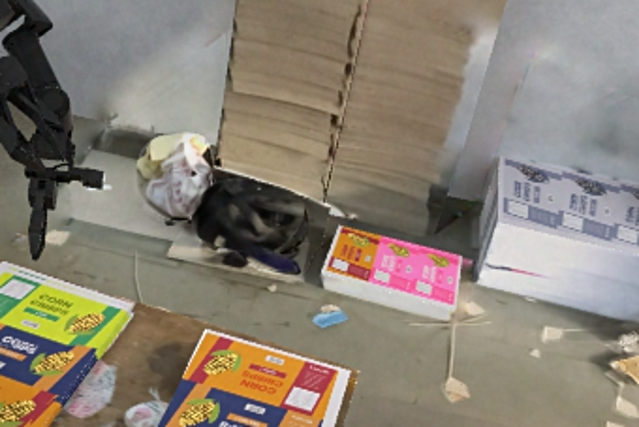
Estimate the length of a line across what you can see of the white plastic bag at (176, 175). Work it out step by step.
True span ≈ 30.7 cm
Edge pixels: (135, 171), (212, 180)
Span in pixels = √((212 − 135)² + (180 − 171)²) = 78 px
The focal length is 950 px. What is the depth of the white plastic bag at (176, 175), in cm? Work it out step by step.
Depth = focal length × true span ÷ span in pixels = 950 × 30.7 ÷ 78 = 373.9 cm
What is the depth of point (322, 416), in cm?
184.0
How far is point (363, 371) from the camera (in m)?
3.109
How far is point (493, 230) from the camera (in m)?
3.488
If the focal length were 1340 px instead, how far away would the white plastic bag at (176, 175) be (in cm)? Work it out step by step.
Depth = focal length × true span ÷ span in pixels = 1340 × 30.7 ÷ 78 = 527.4 cm
